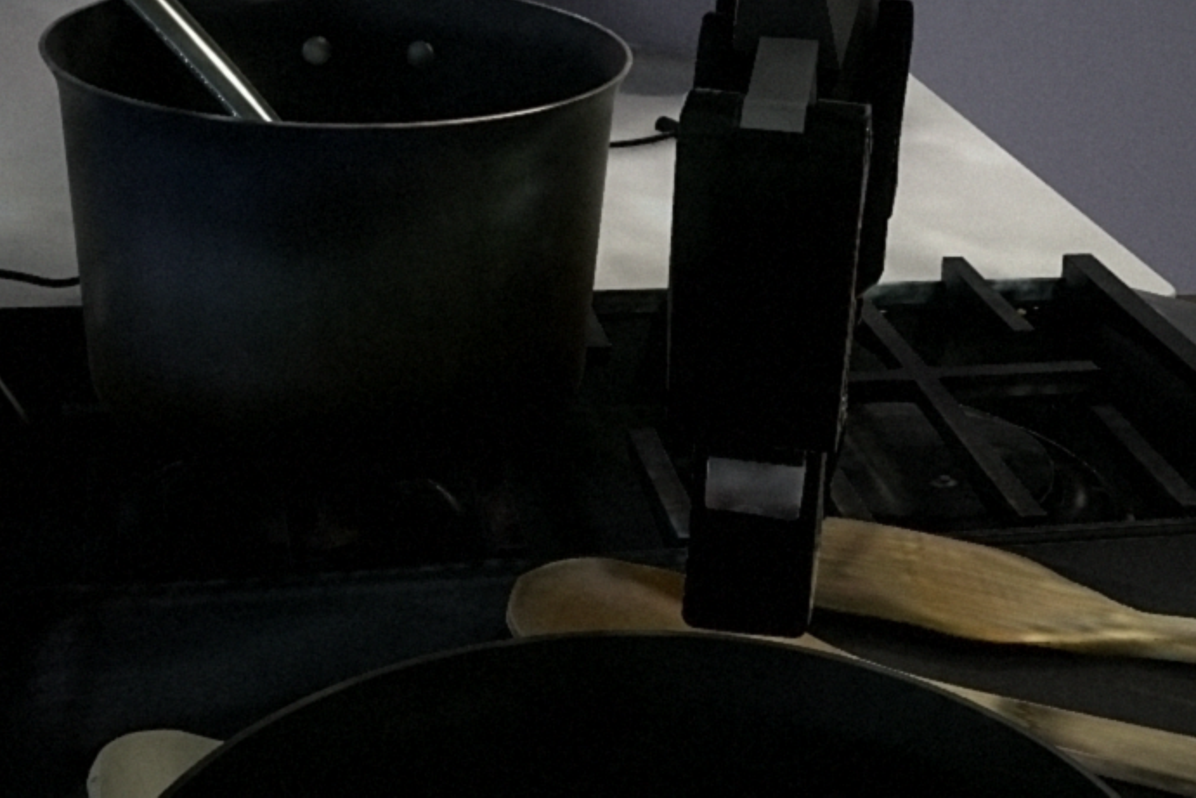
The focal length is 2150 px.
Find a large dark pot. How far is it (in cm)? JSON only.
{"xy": [271, 351], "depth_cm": 66.9}
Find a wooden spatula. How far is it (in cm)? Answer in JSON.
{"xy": [935, 590], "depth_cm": 66.1}
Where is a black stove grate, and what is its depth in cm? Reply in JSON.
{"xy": [935, 385], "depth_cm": 82.2}
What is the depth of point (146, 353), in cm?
68.5
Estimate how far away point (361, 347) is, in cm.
67.2
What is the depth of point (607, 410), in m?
0.903
